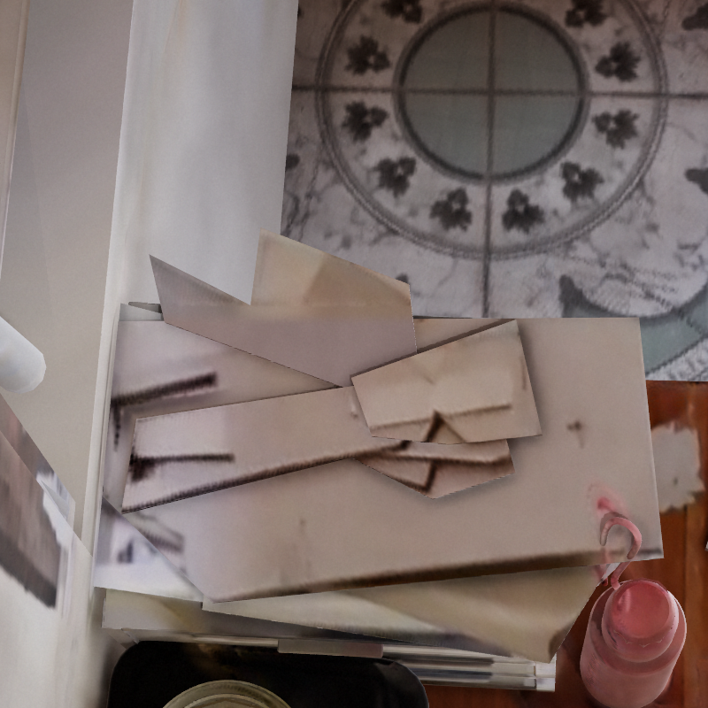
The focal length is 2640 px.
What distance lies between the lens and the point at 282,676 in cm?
179.3

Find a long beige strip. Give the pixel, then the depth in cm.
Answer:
[228, 460], 174.9 cm

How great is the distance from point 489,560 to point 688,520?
0.303m

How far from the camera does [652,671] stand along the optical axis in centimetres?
177.2

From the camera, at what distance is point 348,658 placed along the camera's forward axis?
179.6 centimetres

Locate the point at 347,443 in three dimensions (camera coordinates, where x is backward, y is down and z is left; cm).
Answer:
(-174.3, 5.9, 0.4)

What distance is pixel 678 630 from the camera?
1.778 m

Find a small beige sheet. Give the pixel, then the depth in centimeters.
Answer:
(462,400), 173.9 centimeters

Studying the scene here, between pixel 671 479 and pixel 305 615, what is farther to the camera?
pixel 671 479

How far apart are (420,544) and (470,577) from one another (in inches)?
1.53

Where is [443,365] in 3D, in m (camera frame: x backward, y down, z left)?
(-1.746, 0.007, -0.059)

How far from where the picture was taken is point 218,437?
1754mm

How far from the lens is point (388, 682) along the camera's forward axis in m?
1.792

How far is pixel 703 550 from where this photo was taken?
196.8 centimetres

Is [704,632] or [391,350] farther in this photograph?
[704,632]

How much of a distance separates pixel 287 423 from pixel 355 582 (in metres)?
0.116

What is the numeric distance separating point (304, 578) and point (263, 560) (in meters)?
0.030

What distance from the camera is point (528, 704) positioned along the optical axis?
1943mm
